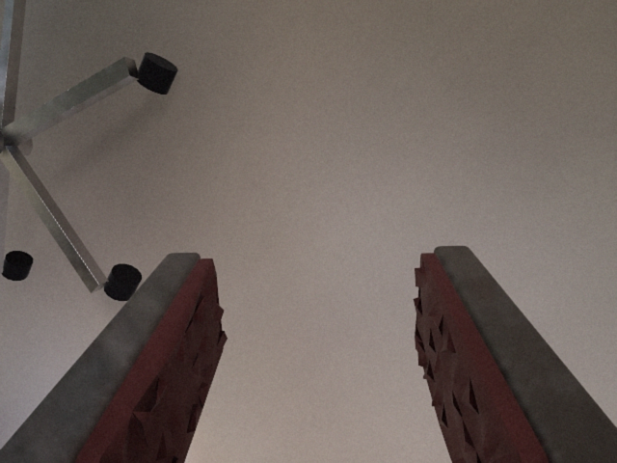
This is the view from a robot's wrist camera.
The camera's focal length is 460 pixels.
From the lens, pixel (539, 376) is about 4.2 centimetres away.
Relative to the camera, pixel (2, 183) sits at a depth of 82.5 centimetres.
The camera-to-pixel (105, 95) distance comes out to 70.0 centimetres.
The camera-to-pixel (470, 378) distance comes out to 4.5 centimetres.
